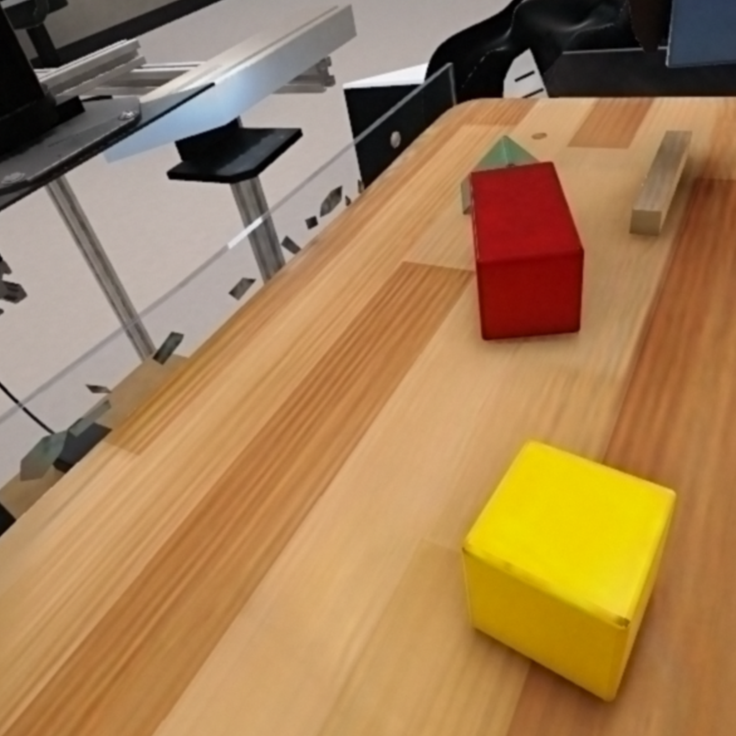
> Need to know the nearer one: the surface at (401, 325) or the yellow cube at (552, 509).
the yellow cube at (552, 509)
> What depth would a depth sensor at the camera report for the red arch block at (548, 302), in millimetres?
180 millimetres
> I need to know which of the surface at (202, 145) and the thin wooden stick at (665, 167) is farther from the camera.
the surface at (202, 145)
> Any idea how far the red arch block at (548, 302) is from the yellow cube at (552, 509), in millimetres?
87 millimetres
